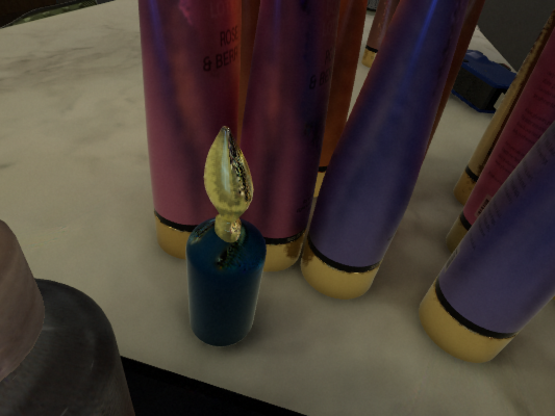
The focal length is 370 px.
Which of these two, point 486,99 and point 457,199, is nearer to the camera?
point 457,199

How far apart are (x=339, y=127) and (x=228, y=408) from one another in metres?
0.200

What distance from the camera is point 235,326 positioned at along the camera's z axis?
0.176 m

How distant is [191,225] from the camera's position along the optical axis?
0.211 metres

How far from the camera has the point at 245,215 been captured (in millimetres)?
207

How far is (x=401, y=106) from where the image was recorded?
5.28 inches

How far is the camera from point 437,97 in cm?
14.2

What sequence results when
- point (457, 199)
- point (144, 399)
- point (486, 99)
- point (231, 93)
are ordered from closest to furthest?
point (144, 399) → point (231, 93) → point (457, 199) → point (486, 99)

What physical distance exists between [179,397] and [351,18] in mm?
204

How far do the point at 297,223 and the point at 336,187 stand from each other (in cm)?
4.2

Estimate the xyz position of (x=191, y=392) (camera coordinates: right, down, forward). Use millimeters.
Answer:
(-26, 56, 112)

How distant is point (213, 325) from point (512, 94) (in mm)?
258

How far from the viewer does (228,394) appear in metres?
0.111

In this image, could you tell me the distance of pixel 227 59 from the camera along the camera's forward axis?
16.6 centimetres

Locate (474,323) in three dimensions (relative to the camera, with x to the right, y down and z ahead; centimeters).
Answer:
(9.9, 5.8, 18.3)

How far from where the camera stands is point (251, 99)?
0.162 m
